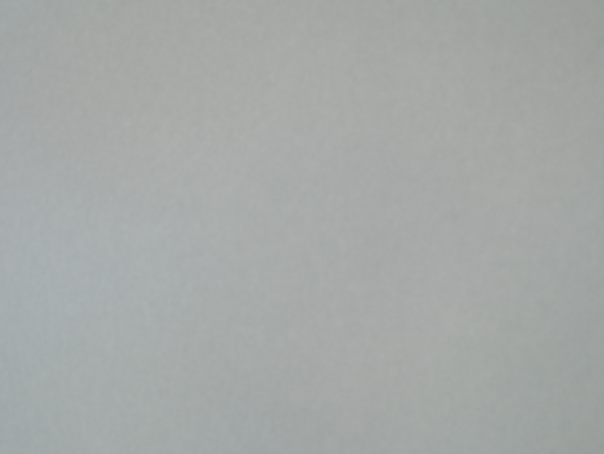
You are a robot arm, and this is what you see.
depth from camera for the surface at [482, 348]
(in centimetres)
21 cm
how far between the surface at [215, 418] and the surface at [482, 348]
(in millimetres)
52 mm
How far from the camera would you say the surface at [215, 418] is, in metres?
0.25 m
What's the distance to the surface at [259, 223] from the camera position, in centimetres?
24 cm
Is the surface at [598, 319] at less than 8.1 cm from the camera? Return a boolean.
False
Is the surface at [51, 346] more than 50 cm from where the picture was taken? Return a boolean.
False
